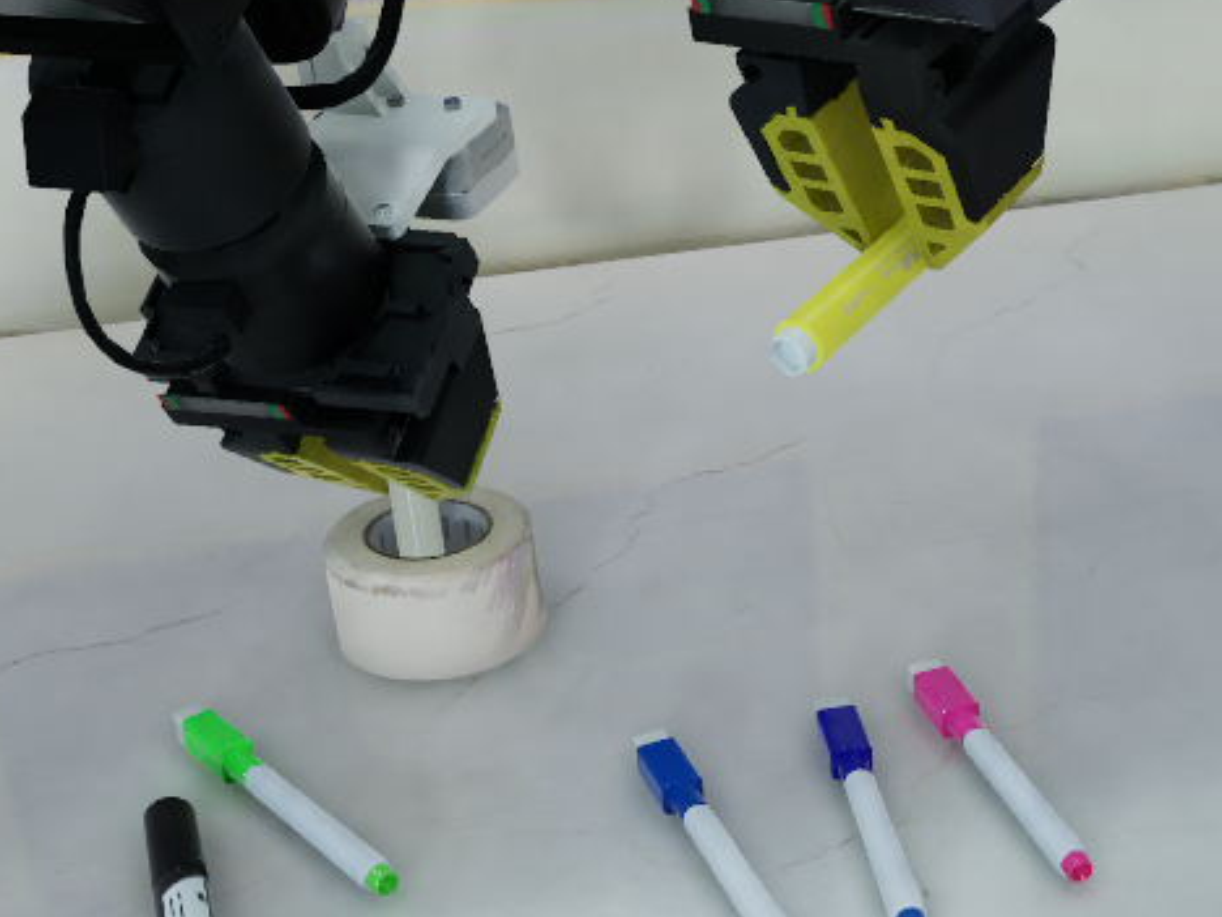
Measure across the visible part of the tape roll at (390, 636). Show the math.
Actual size ≈ 6.8 cm
Edges: (332, 596), (540, 572)
Size in pixels = √((540 - 332)² + (596 - 572)²) = 209 px
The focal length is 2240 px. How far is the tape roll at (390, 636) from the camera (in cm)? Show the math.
Depth = focal length × actual size / size in pixels = 2240 × 6.8 / 209 = 72.9 cm
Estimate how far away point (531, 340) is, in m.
0.977
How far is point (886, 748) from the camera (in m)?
0.699
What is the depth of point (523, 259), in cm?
106.1
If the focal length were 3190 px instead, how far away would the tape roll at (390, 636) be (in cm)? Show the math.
Depth = focal length × actual size / size in pixels = 3190 × 6.8 / 209 = 103.8 cm
